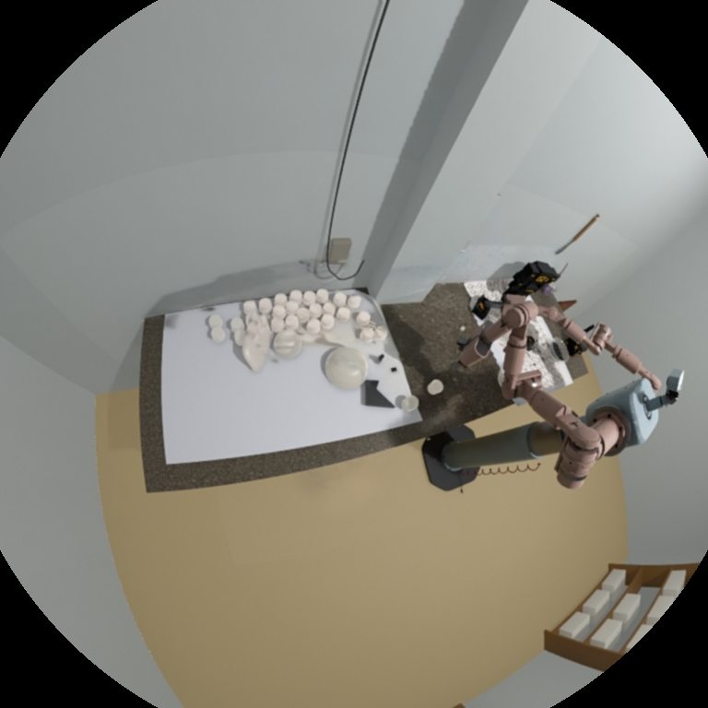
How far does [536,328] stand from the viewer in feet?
4.472

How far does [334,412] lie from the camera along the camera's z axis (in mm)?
941

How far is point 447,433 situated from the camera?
1.792m

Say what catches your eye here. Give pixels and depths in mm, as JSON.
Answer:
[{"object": "round off-white container", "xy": [290, 348], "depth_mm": 944}]

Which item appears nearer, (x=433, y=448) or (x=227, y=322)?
(x=227, y=322)

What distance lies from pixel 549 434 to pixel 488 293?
0.799 metres

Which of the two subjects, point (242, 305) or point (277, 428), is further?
point (242, 305)

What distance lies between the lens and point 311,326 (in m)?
1.013

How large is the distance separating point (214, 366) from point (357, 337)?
0.547 meters

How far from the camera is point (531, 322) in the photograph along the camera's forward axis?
137.1 centimetres

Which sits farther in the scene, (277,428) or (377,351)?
(377,351)

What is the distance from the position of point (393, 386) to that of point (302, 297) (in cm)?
50.2

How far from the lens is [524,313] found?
67.1cm

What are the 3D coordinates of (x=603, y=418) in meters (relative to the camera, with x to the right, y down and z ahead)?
(0.757, 0.195, 0.592)

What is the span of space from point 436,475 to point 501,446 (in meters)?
0.605

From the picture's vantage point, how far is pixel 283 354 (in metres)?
0.959

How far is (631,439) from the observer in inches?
20.23

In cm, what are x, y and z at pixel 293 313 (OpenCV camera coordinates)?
(-23.1, -15.3, 104.4)
